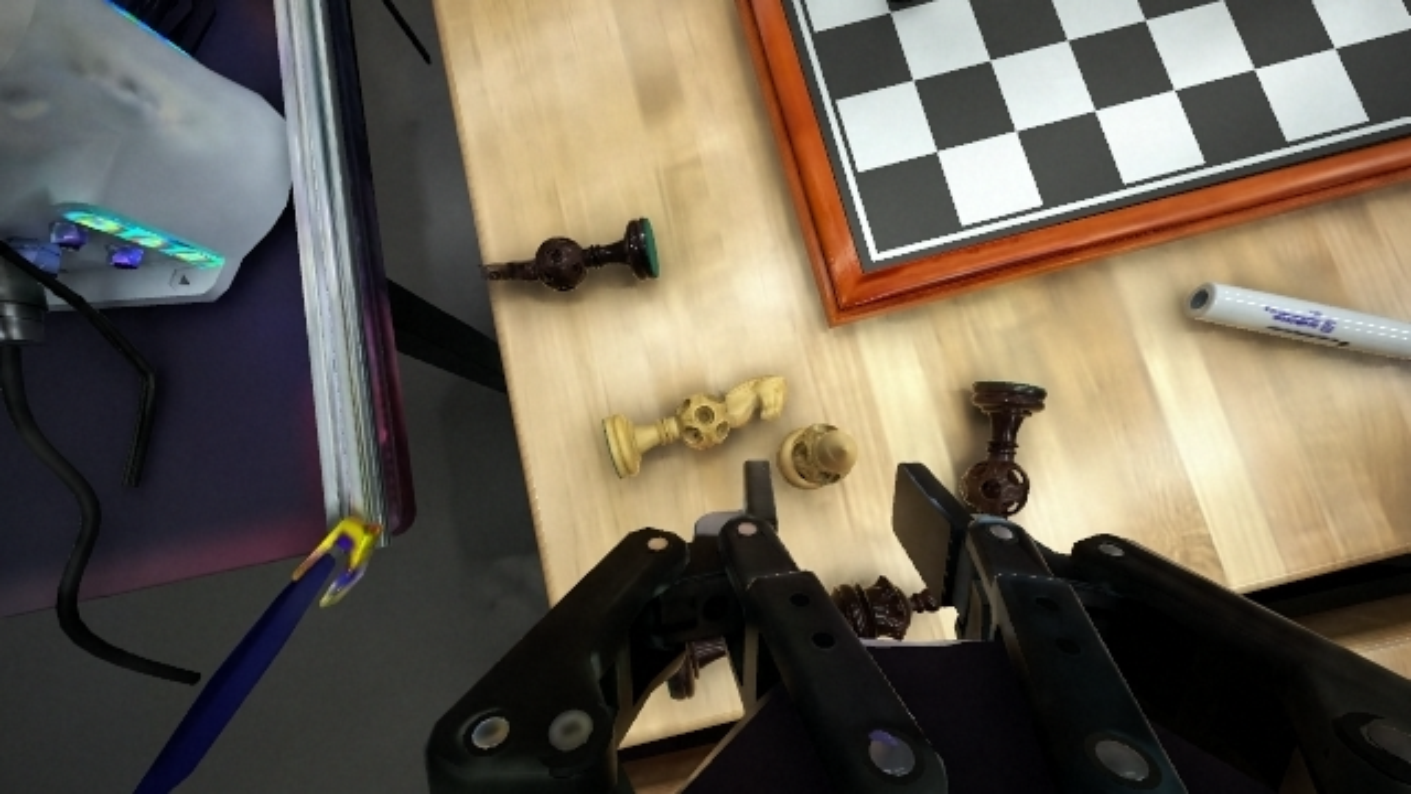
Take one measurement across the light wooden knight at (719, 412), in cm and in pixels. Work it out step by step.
True span ≈ 8.7 cm
Endpoints: (608, 450), (787, 390)
Span in pixels = sqrt((787 - 608)^2 + (450 - 390)^2) = 189 px
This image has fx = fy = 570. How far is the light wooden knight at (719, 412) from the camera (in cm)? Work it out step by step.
Distance from the camera = focal length * true span / span in pixels = 570 * 8.7 / 189 = 26.2 cm
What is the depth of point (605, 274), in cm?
29.6
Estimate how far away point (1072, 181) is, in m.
0.27
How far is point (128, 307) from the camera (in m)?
0.40
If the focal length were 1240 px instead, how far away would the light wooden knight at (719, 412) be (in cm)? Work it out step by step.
Distance from the camera = focal length * true span / span in pixels = 1240 * 8.7 / 189 = 57.1 cm
